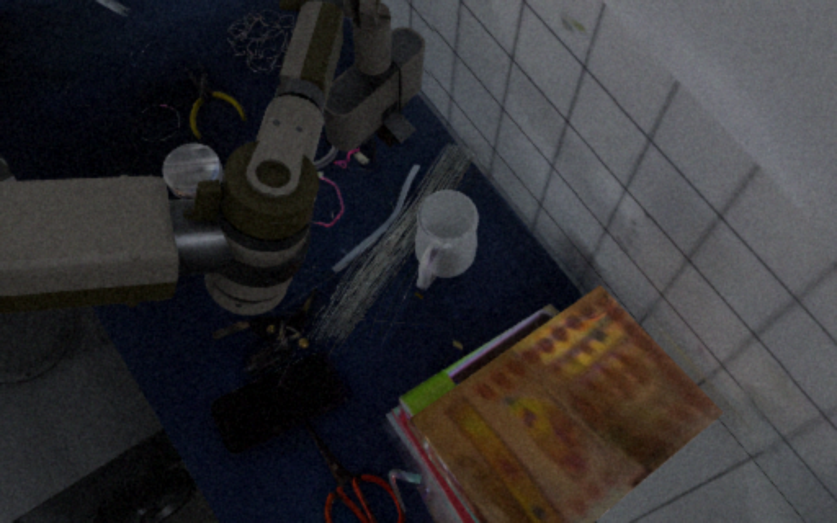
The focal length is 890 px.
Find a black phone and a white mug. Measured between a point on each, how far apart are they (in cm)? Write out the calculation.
Black phone: pixel (285, 406), depth ≈ 111.7 cm
White mug: pixel (448, 247), depth ≈ 110.7 cm
Gap in the image plane ≈ 28.4 cm
Depth gap = 111.7 - 110.7 = 1.0 cm
Straight-line distance = √(gap in the image plane² + depth gap²) = √(28.4² + 1.0²) = 28.4 cm
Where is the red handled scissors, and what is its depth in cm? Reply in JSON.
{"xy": [345, 474], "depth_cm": 109.3}
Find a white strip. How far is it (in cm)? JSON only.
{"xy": [363, 244], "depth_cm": 121.6}
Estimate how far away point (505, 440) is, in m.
1.010
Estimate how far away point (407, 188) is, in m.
1.248
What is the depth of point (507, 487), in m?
0.989
